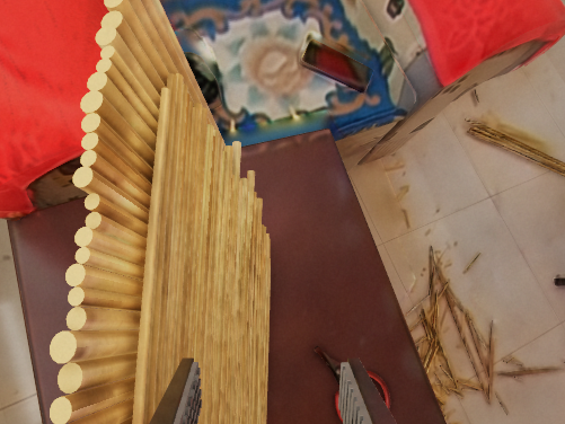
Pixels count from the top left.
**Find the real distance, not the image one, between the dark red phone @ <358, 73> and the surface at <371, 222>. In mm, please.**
530 millimetres

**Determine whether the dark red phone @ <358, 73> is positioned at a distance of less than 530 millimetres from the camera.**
No

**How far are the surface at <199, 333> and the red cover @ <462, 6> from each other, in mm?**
838 millimetres

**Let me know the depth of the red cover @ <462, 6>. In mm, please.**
733 millimetres

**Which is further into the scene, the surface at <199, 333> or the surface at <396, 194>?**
The surface at <396, 194>

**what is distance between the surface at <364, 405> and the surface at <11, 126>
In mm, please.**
513 millimetres

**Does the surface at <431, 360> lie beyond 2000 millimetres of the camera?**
No

